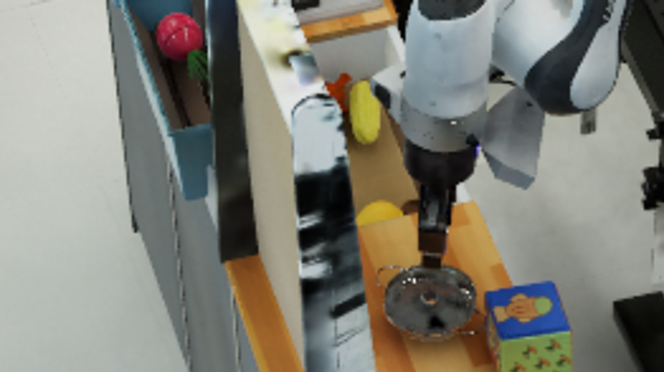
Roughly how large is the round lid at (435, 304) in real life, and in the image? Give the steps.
True size ≈ 10.0 cm
Endpoints: (382, 304), (476, 304)
Apparent size = 476 - 382 = 94 px
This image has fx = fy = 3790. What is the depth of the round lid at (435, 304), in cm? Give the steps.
Depth = focal length · true size / apparent size = 3790 · 10.0 / 94 = 403.2 cm
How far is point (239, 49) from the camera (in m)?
3.959
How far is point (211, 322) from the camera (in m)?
4.467
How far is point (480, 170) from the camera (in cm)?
508.8
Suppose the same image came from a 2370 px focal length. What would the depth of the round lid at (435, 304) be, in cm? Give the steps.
Depth = focal length · true size / apparent size = 2370 · 10.0 / 94 = 252.1 cm
